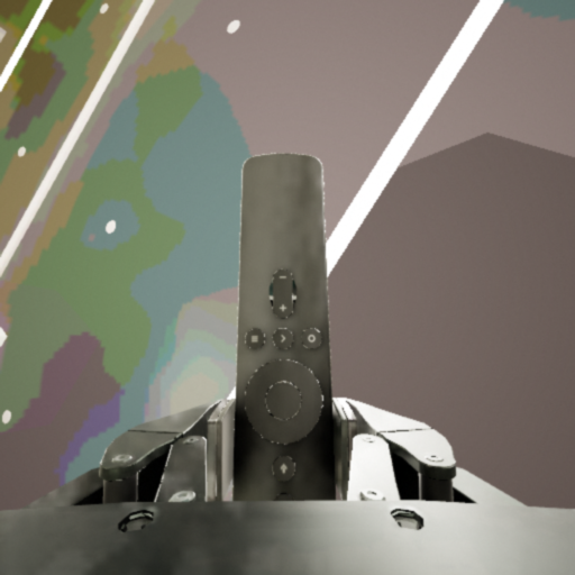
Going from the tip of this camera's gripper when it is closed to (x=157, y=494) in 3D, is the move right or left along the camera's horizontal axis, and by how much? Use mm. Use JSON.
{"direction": "left", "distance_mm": 20}

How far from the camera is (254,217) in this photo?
125 millimetres

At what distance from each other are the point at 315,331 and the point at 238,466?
0.055 m

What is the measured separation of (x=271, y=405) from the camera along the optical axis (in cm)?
10.7

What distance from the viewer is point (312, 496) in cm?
10.1

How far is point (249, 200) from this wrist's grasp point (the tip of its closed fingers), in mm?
97

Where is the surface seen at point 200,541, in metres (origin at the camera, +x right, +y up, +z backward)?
(-0.007, -0.021, -0.025)

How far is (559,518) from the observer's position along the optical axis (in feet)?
0.090

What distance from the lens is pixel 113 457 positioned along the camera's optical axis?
0.060 m

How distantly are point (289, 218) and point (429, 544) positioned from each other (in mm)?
112

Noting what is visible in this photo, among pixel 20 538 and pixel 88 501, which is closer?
pixel 20 538

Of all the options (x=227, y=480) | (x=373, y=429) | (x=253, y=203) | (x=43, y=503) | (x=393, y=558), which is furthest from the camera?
(x=253, y=203)

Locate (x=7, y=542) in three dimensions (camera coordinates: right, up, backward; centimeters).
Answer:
(-2.3, -2.1, -2.5)

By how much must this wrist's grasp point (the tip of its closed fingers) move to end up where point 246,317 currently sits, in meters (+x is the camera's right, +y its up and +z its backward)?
(-0.015, 0.046, -0.001)

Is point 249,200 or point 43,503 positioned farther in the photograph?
point 249,200

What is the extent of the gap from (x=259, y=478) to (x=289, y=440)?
0.016 meters

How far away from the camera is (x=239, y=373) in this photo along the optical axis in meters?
0.112

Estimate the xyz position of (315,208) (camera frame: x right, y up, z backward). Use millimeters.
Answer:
(12, 34, -127)

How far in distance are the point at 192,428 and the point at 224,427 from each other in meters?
0.018

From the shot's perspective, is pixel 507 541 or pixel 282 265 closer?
pixel 507 541

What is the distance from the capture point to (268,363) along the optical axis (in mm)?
110

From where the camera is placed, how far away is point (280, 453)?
103 millimetres

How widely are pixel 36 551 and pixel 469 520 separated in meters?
0.037

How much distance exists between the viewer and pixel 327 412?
0.109 metres

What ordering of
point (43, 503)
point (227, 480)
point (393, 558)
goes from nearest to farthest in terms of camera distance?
point (393, 558) → point (43, 503) → point (227, 480)
